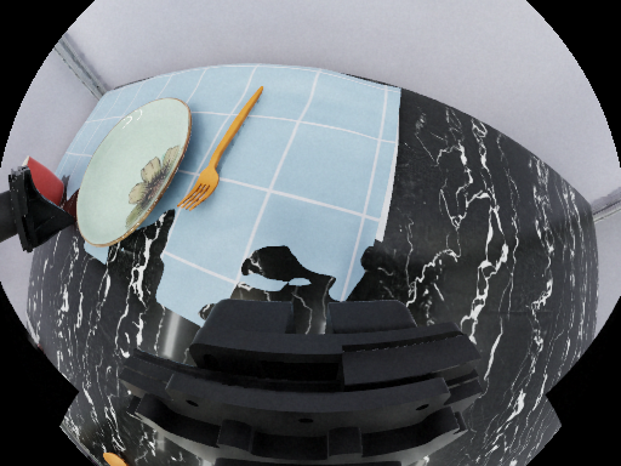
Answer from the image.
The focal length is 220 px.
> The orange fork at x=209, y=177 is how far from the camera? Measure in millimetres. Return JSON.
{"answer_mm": 185}
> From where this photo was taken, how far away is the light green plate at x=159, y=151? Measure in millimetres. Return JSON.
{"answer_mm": 193}
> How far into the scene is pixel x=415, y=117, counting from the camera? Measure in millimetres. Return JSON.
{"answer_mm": 207}
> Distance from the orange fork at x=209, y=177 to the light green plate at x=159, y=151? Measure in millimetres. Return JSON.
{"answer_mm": 86}
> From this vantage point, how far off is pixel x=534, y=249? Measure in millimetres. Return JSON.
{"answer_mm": 160}
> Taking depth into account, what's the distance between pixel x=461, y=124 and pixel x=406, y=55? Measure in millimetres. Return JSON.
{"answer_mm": 111}
